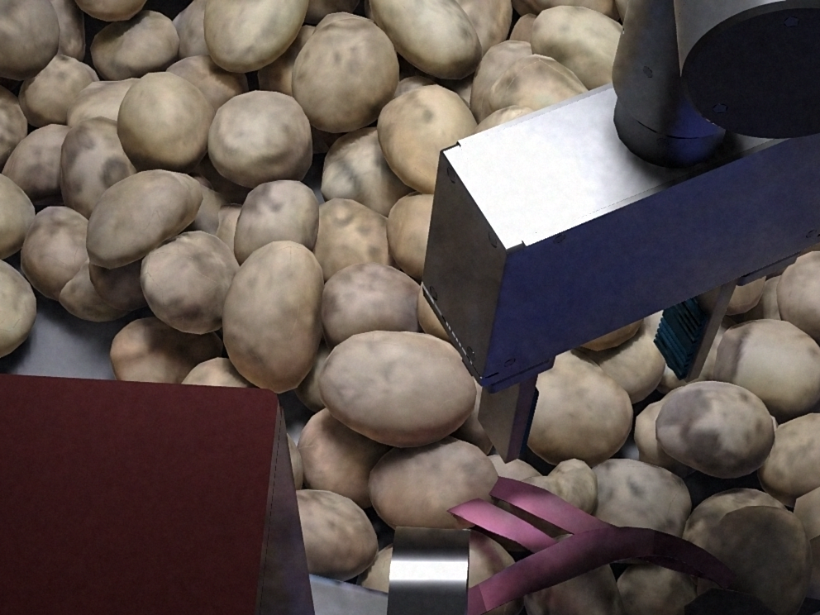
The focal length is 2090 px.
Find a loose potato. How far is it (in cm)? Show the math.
Pixel: (383, 376)
Edges: (318, 386), (476, 392)
Apparent span = sqrt((476 - 318)^2 + (392 - 386)^2) = 158 px
Actual span ≈ 6.7 cm
Depth = focal length * actual span / apparent span = 2090 * 6.7 / 158 = 88.6 cm
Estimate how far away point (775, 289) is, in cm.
94.0
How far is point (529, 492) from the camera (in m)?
0.866
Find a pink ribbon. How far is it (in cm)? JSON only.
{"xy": [528, 500], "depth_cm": 86.4}
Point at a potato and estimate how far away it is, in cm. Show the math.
Pixel: (162, 216)
Edges: (86, 248), (193, 178)
Apparent span = sqrt((193 - 86)^2 + (248 - 178)^2) = 128 px
Actual span ≈ 5.5 cm
Depth = focal length * actual span / apparent span = 2090 * 5.5 / 128 = 89.8 cm
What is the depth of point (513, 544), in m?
0.897
